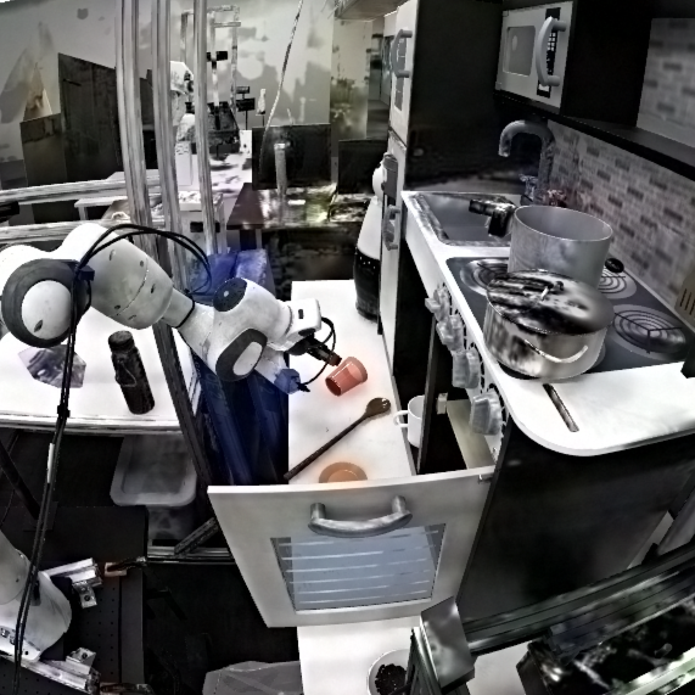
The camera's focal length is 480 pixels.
<question>How far does the camera sit from the grey pot located at (x=550, y=233)? No need to be exact.</question>
<answer>0.56 meters</answer>
<question>How far does the camera sit from the microwave door located at (x=522, y=56)? No need to be exact.</question>
<answer>0.62 meters</answer>
<question>How far does the camera sit from the oven door located at (x=415, y=532)? No need to be exact.</question>
<answer>0.51 meters</answer>
<question>How far does the camera sit from the spot at pixel (x=104, y=450)? No need to be exact.</question>
<answer>2.13 meters</answer>
